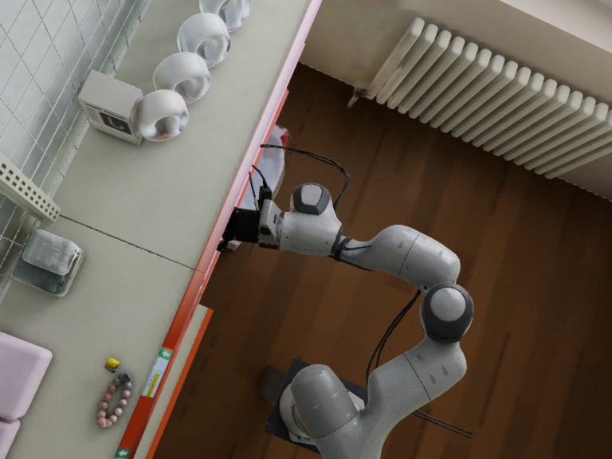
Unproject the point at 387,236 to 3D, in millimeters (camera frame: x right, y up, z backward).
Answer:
(177, -15, -1348)

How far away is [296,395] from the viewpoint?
4.128ft

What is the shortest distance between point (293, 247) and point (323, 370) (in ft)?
0.908

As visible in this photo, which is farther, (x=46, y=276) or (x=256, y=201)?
(x=256, y=201)

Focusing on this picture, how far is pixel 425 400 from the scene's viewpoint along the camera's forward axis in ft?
4.092

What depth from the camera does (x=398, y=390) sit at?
4.044 ft

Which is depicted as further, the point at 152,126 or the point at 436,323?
the point at 436,323

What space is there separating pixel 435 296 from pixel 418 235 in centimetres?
16.9

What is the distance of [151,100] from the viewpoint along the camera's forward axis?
42.99 inches

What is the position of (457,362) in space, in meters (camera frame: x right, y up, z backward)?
(0.303, -0.268, -1.244)

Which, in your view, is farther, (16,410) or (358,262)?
(358,262)

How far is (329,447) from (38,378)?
0.564 m

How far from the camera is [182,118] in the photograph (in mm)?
1146

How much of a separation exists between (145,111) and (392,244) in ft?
1.895

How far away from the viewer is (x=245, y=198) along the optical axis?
249.7cm

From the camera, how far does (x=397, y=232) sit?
1347 millimetres

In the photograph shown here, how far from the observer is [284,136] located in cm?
256.8
